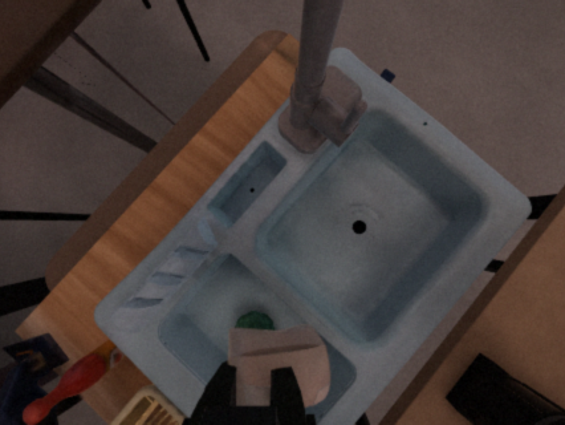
The red ketchup bottle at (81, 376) lies roughly 218 mm from the fingertips.
To aim the arm at the grey toy faucet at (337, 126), jog it 61 mm right and 186 mm up.
Moving straight along its axis, the tool tip reaches the level of the grey toy faucet after 13 mm.
